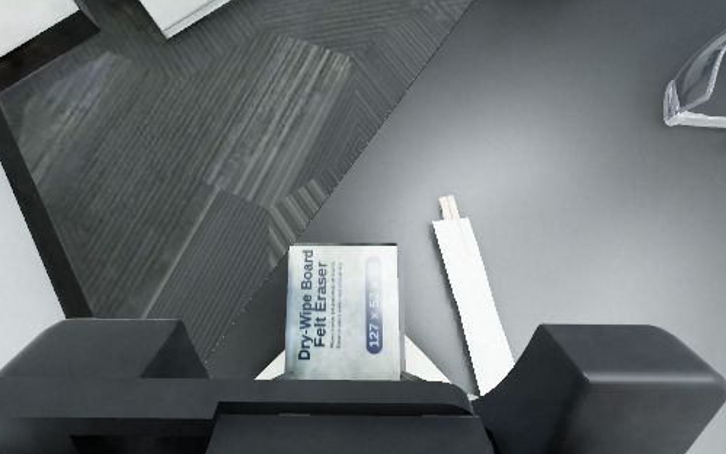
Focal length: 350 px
nearer the camera, point [348, 35] or the clear safety glasses at [704, 60]	the clear safety glasses at [704, 60]
nearer the camera, the long white strip at [477, 310] or point [154, 61]	the long white strip at [477, 310]
nearer the camera, point [51, 13] or point [528, 301]	point [528, 301]
nearer the camera, point [515, 301] or point [130, 137]	point [515, 301]
the long white strip at [477, 310] to the clear safety glasses at [704, 60] dist	185 mm
